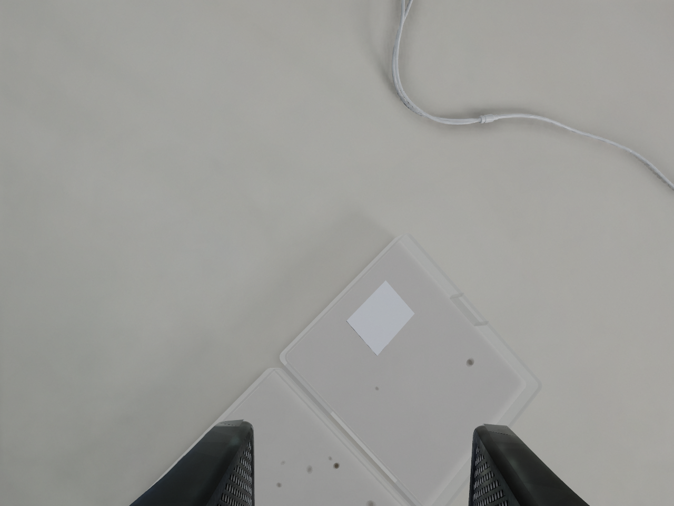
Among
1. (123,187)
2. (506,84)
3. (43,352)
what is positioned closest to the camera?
(43,352)

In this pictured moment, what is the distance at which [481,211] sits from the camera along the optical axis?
36.5 cm

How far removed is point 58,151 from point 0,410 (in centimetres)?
11.6

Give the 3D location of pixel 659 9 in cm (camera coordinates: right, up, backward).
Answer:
(21.2, 16.0, -43.1)

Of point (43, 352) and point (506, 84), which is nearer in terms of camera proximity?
point (43, 352)

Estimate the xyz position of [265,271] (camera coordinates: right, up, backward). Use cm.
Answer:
(-3.5, -0.9, -32.1)

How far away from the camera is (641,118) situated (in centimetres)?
41.2

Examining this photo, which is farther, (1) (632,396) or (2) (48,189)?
(1) (632,396)

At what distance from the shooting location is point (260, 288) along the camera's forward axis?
319 millimetres

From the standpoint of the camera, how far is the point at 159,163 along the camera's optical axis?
31.2 cm

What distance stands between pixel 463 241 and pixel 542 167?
70 millimetres

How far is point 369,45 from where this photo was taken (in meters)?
0.36

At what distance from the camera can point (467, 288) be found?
1.163 ft

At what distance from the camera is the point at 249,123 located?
1.081ft

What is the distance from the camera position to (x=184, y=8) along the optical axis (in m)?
0.33

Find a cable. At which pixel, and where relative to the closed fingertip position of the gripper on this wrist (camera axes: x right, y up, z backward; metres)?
(488, 119), offset (0.081, 0.114, -0.248)

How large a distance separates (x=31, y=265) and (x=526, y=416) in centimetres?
26.0

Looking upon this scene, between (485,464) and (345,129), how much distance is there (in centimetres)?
26.0
